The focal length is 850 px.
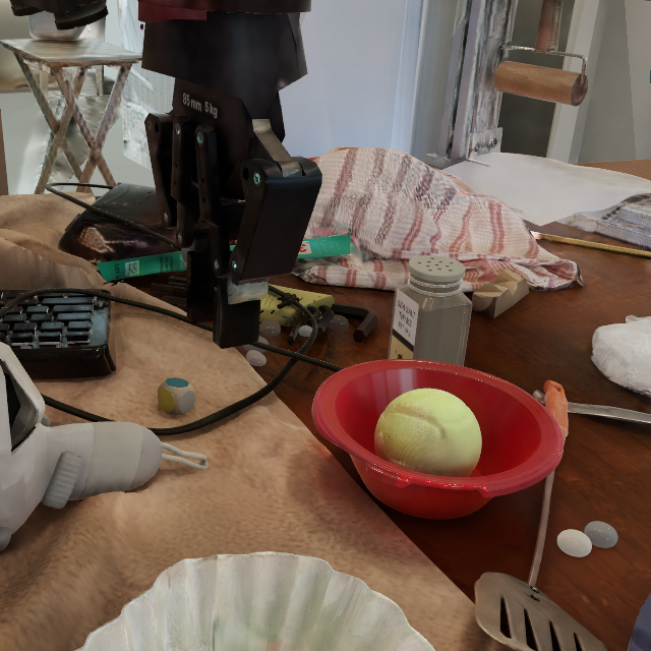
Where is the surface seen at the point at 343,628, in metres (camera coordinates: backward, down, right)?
(-0.346, 0.123, 0.007)

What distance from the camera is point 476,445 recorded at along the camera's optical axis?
48.8 centimetres

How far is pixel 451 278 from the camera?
56.5 centimetres

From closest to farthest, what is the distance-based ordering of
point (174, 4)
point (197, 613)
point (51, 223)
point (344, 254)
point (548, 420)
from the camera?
point (174, 4) < point (197, 613) < point (548, 420) < point (344, 254) < point (51, 223)

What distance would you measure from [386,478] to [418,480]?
0.017 meters

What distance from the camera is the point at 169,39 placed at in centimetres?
34.9

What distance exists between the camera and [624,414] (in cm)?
60.0

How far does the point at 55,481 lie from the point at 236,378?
189 millimetres

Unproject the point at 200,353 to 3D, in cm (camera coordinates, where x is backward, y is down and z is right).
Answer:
(-65.0, 2.1, -9.5)

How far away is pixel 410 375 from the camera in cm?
56.0

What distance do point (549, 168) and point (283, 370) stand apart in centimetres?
62.8

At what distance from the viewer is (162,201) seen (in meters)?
0.436

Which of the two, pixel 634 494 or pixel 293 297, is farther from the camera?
pixel 293 297

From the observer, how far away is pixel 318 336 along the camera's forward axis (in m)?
0.690

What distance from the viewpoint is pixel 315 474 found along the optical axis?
1.693ft

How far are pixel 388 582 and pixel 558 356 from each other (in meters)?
0.327

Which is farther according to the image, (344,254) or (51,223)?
(51,223)
